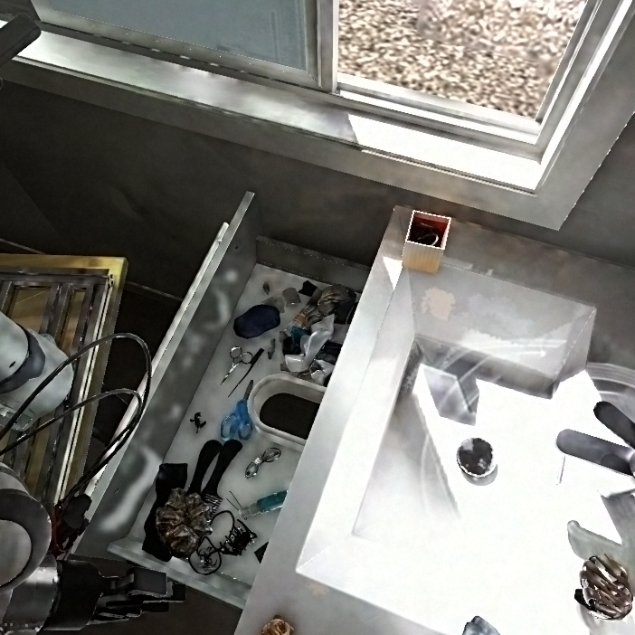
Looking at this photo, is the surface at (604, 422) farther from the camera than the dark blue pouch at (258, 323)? No.
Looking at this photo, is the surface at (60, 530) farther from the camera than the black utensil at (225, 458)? No.
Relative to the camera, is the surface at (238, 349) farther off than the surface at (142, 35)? Yes.
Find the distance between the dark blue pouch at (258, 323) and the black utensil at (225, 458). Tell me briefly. I get 0.29 m.
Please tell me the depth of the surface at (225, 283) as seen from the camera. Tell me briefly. That's 1.16 m.
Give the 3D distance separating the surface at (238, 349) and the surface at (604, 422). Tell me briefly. My estimate is 0.74 m.
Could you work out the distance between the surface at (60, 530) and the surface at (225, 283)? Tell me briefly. About 0.60 m, straight-line.
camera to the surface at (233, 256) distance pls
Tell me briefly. Looks like 1.16 m.
